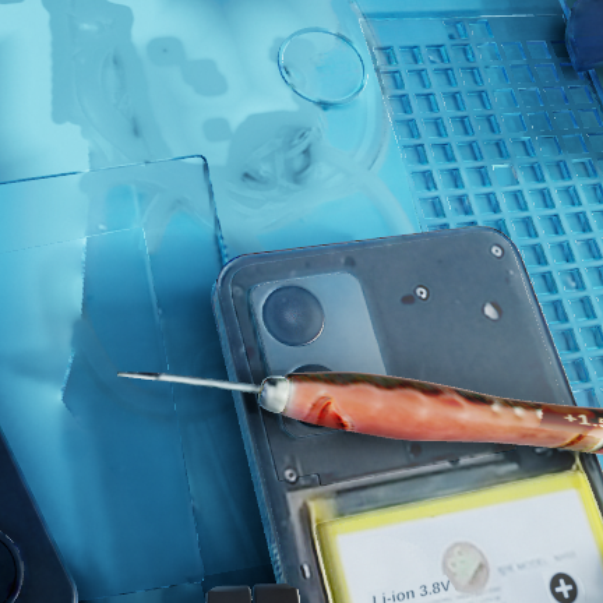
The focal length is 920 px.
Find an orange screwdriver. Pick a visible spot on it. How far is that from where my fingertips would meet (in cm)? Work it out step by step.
Where the fingertips would meet: pixel (250, 594), depth ≈ 17.9 cm
Orange screwdriver: pixel (359, 399), depth ≈ 18.1 cm
Ahead = object depth − fingertip depth = 18.1 − 17.9 = 0.2 cm
Right of the fingertips ≈ 2.2 cm
Down from the fingertips ≈ -3.8 cm
Distance = √(ahead² + right² + down²) = √(0.2² + 2.2² + (-3.8)²) = 4.4 cm
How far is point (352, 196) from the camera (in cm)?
24.9
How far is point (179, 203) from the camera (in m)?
0.240
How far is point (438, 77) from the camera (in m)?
0.273
